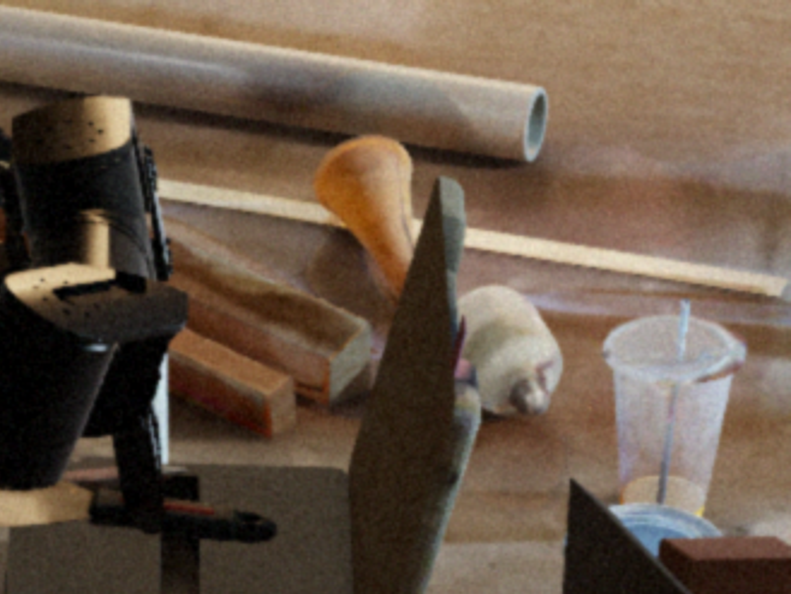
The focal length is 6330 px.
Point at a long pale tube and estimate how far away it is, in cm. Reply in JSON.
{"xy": [268, 94], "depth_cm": 507.3}
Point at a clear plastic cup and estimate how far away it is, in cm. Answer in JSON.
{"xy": [657, 381], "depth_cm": 445.5}
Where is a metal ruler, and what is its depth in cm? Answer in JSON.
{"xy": [768, 282], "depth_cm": 485.1}
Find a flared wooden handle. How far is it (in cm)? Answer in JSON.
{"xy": [373, 205], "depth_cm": 487.2}
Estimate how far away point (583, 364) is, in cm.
475.9
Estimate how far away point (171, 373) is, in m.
4.727
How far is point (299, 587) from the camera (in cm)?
437.4
